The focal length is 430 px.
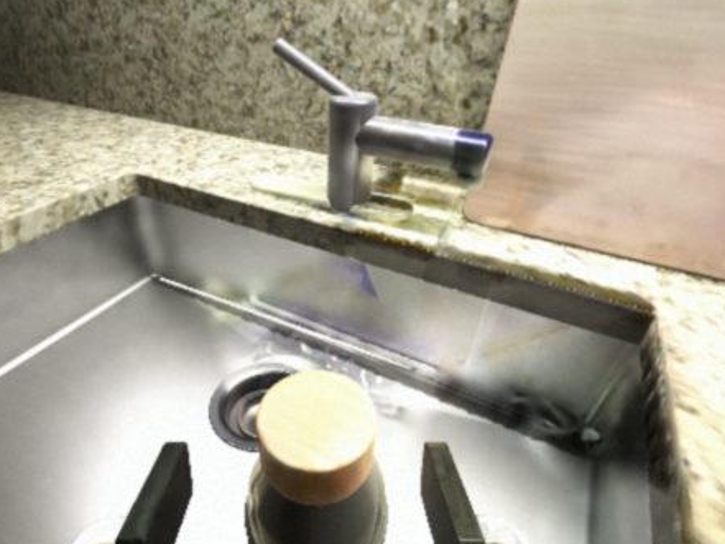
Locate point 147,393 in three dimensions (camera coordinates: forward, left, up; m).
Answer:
(0.442, 0.235, -0.132)

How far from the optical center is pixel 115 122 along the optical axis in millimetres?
688

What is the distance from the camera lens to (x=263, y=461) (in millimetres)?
157

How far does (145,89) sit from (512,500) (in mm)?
755

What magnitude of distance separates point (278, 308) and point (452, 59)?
350mm

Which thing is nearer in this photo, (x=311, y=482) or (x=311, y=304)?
(x=311, y=482)

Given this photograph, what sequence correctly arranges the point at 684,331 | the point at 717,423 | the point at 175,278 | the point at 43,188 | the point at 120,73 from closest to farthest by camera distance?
the point at 717,423, the point at 684,331, the point at 43,188, the point at 175,278, the point at 120,73

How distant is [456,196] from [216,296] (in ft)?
1.129

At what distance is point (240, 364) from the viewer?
19.27 inches

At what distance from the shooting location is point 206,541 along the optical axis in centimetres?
33.0

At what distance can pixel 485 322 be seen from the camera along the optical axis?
422 mm

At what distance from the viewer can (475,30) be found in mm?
451

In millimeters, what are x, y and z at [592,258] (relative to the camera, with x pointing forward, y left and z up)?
(397, -198, 11)

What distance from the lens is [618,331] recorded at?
35.5cm

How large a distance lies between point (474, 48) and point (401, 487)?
1.433 feet

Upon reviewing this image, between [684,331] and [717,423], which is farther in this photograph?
[684,331]

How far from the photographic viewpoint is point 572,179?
1.304 ft

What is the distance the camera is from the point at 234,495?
36.3 cm

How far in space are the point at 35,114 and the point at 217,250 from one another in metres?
0.503

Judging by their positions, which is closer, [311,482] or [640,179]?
[311,482]

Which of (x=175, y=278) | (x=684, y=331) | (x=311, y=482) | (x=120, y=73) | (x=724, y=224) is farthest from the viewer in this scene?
(x=120, y=73)

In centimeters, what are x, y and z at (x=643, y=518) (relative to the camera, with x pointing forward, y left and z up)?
(28.8, -17.4, -15.5)

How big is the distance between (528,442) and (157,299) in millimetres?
484
